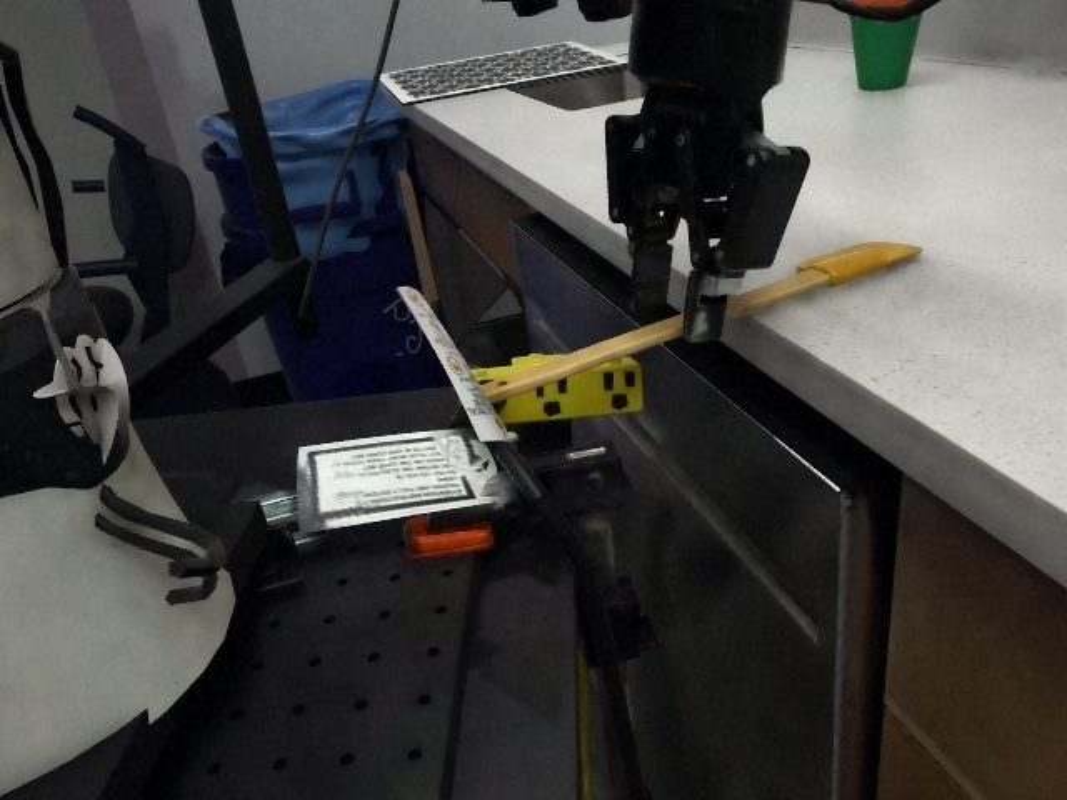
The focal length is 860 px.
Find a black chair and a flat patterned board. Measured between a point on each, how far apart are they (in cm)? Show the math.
Black chair: pixel (162, 235), depth ≈ 190.1 cm
Flat patterned board: pixel (512, 74), depth ≈ 148.6 cm
Difference in the image plane ≈ 81.4 cm
Depth difference = 190.1 - 148.6 = 41.5 cm
Straight-line distance = sqrt(difference in the image plane^2 + depth difference^2) = sqrt(81.4^2 + 41.5^2) = 91.4 cm
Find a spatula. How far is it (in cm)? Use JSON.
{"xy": [827, 274], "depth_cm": 49.6}
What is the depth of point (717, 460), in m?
0.560
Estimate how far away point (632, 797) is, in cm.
45.9
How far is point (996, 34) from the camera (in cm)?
102.2
